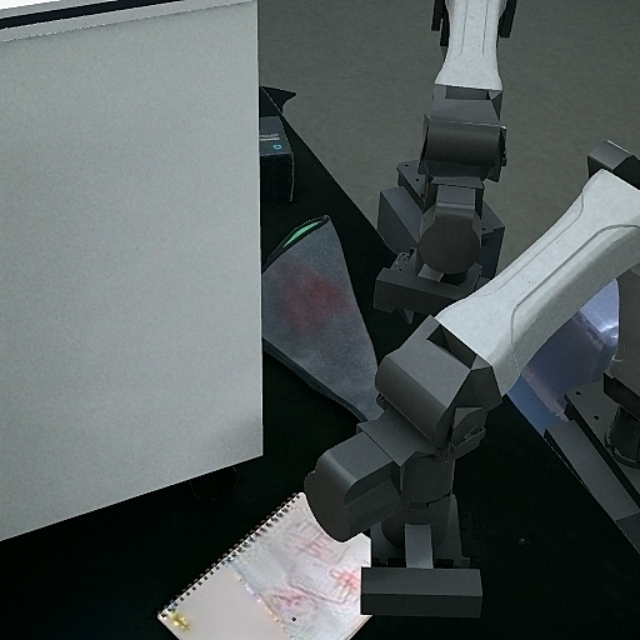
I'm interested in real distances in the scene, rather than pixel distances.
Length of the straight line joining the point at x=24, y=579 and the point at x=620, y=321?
25.0 inches.

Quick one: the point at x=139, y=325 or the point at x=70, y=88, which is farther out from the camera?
The point at x=139, y=325.

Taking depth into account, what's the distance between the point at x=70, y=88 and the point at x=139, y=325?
9.1 inches.

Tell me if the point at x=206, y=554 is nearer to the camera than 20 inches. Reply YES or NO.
NO.

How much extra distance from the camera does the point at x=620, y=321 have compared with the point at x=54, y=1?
11.9 inches.

